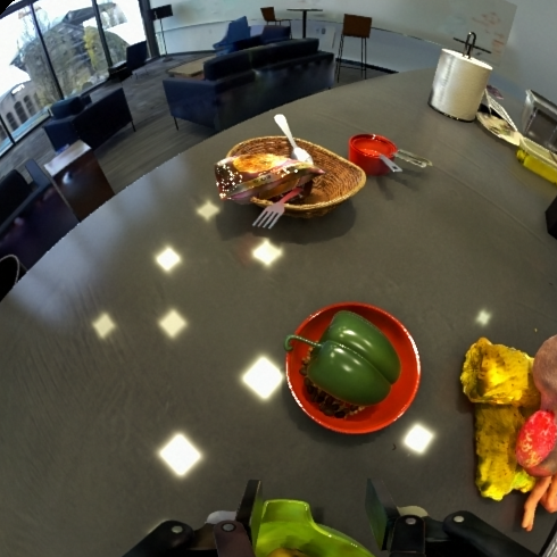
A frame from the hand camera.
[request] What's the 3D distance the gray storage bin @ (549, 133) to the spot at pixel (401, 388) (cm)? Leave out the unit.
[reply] 117.5
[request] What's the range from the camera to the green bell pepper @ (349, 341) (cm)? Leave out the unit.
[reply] 22.2
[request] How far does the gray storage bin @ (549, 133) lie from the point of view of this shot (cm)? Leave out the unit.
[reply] 61.0
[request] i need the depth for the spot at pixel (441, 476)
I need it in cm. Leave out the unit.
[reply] 21.9
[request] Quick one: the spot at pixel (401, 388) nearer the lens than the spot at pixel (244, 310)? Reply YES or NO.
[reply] YES
